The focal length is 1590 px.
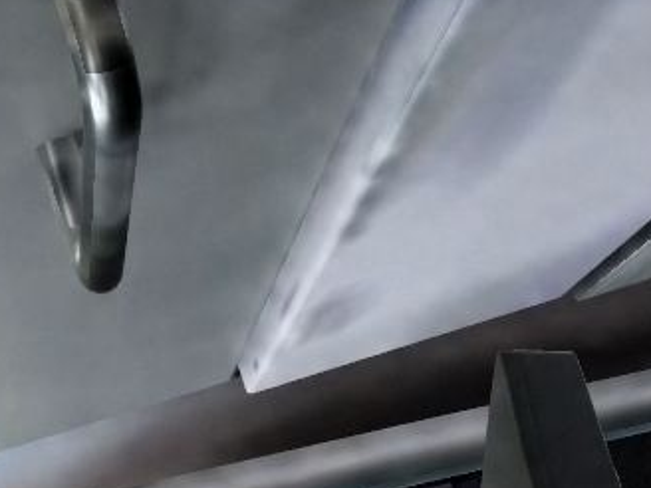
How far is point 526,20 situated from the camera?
31.2 cm

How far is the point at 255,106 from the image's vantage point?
13.06 inches

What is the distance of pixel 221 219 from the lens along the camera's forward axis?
1.329ft

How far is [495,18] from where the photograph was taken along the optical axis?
305 millimetres

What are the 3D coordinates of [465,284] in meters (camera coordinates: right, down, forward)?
(0.049, 0.014, 0.564)

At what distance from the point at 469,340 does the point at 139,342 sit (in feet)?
1.312

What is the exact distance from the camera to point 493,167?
0.415 metres

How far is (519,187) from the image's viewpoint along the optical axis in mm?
447

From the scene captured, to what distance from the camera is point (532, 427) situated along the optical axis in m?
0.129

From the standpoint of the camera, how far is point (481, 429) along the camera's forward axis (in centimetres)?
67.6

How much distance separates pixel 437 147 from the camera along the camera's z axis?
0.378 metres

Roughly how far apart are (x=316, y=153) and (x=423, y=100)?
0.048 m

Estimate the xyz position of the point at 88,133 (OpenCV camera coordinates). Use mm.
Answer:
(-33, -15, 219)

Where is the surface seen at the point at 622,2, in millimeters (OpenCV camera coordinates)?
(58, -48, 322)
